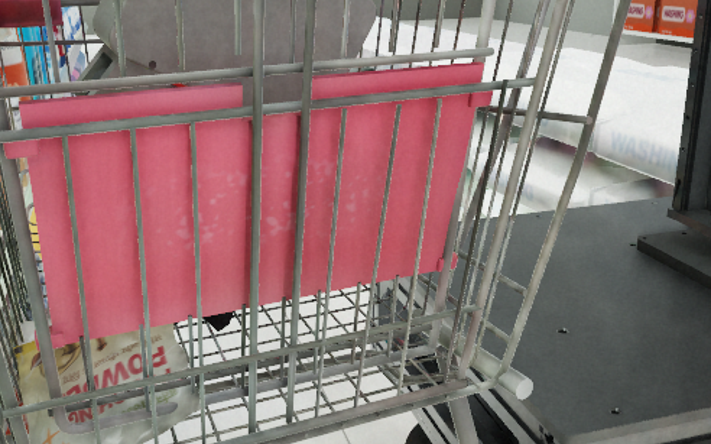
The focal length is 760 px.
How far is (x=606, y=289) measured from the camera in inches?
34.45

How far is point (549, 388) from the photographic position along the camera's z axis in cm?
67.8

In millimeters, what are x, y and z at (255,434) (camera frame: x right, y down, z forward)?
(-70, 148, 529)

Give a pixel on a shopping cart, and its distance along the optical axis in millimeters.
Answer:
(127, 181), 407 millimeters

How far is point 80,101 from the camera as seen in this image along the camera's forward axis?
37.1cm

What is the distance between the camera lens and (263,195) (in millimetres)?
449

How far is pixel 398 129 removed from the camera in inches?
17.41

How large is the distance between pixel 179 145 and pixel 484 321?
0.312 meters

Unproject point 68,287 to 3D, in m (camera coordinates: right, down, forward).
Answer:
(-0.163, 0.037, 0.431)

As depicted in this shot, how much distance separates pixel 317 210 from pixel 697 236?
27.59 inches

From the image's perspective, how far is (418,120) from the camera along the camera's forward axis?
0.462 meters

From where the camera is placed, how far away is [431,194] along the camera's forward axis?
502 mm

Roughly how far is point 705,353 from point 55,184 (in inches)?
24.21

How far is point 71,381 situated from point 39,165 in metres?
0.216

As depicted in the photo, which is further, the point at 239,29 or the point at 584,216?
the point at 584,216

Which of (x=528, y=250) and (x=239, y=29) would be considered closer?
(x=239, y=29)

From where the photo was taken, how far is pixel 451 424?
33.93 inches

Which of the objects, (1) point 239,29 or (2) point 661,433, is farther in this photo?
(2) point 661,433
